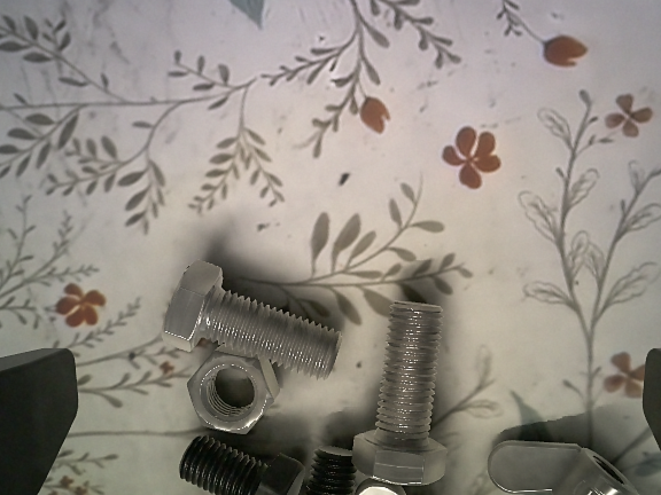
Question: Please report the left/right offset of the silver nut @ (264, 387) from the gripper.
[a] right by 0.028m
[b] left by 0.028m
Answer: b

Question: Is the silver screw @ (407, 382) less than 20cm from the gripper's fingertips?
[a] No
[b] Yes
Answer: b

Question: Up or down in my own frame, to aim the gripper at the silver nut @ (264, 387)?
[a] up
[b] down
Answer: b

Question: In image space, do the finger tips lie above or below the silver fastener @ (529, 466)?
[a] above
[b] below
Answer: a

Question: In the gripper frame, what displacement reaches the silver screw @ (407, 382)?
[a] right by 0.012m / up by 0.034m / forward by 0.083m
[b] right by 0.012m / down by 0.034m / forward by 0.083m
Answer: b

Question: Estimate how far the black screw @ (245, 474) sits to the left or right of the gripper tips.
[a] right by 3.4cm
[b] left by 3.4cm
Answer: b

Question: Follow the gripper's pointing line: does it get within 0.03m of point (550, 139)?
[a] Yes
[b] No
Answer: b

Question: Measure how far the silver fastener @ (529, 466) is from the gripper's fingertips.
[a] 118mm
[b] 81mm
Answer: a

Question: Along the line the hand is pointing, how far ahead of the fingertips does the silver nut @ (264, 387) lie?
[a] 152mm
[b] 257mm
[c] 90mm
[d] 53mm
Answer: c

